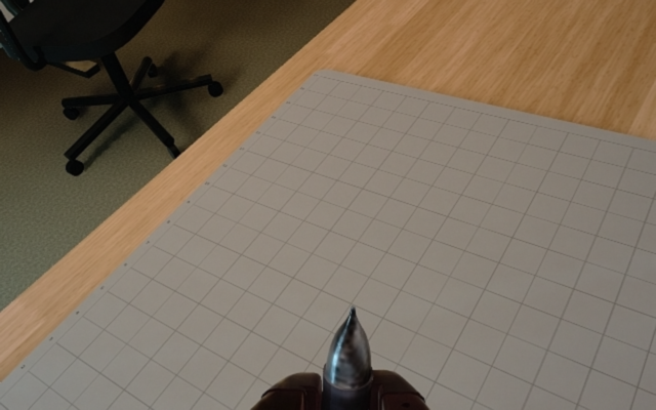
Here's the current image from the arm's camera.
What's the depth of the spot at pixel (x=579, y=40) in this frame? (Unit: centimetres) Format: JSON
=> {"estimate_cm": 57.4}
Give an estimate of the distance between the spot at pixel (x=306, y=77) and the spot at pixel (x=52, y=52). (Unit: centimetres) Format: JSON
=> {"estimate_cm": 138.5}
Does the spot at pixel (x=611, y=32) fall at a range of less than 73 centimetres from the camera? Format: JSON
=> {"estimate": true}
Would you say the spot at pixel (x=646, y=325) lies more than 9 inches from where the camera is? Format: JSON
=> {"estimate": true}
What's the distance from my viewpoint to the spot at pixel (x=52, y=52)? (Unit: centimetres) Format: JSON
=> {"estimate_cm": 169.9}
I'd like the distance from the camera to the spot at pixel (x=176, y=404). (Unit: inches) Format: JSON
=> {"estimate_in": 14.5}
